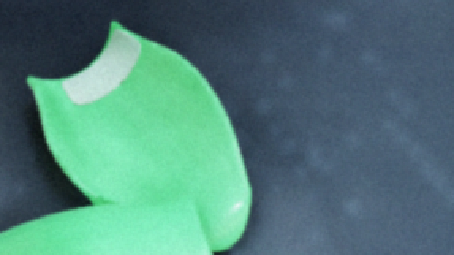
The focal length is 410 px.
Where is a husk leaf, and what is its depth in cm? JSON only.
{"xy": [160, 132], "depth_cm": 8.9}
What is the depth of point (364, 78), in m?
0.109
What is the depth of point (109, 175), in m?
0.083
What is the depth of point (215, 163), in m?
0.080
